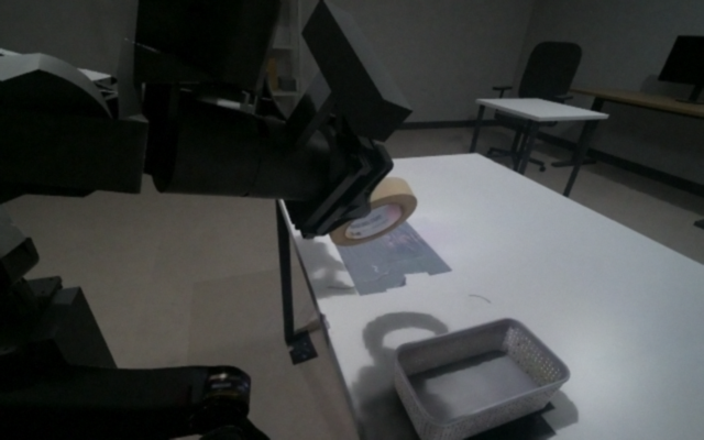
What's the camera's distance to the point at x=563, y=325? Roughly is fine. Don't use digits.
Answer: twenty inches
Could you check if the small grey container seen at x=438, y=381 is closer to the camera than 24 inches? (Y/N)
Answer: Y
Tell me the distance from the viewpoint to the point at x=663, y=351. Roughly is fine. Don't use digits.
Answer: eighteen inches
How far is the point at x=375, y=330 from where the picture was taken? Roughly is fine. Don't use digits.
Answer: nineteen inches
